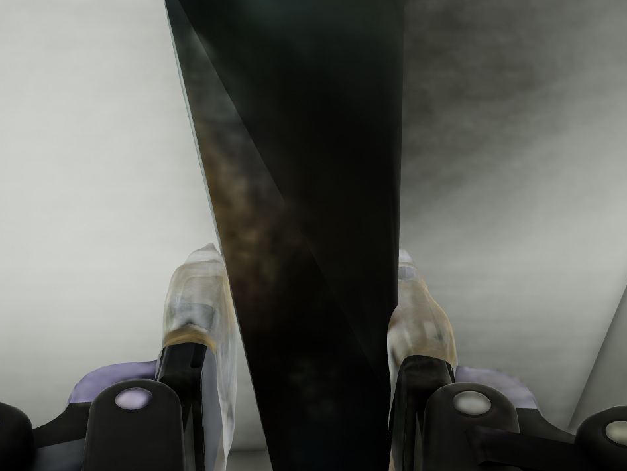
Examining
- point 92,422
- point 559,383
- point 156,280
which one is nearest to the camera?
point 92,422

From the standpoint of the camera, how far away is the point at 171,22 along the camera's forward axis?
0.117 meters

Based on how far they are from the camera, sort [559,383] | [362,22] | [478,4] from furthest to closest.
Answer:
[559,383] → [478,4] → [362,22]

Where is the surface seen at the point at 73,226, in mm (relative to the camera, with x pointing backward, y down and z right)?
(-304, -3, -91)

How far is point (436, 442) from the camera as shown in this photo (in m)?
0.096

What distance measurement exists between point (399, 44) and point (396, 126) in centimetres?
2.3

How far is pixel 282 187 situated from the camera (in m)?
0.119

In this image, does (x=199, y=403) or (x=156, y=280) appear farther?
(x=156, y=280)

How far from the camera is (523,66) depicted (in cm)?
27.0

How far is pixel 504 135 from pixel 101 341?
189mm

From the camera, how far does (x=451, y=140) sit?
0.289 m

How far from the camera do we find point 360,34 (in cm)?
15.5

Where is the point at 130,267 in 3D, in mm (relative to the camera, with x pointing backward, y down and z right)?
(-320, 13, -73)

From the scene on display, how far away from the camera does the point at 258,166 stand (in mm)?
118

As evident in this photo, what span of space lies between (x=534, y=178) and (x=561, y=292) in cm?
6.7

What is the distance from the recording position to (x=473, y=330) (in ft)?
1.175

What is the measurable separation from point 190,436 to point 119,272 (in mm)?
218

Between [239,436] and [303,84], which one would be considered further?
[239,436]

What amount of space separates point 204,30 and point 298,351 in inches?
1.95

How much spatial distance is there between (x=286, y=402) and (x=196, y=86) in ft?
0.160

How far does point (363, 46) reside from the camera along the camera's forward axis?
0.504 feet

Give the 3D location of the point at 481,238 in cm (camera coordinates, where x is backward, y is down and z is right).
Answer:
(-32.2, 0.1, 6.7)

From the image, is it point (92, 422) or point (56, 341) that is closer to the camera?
point (92, 422)
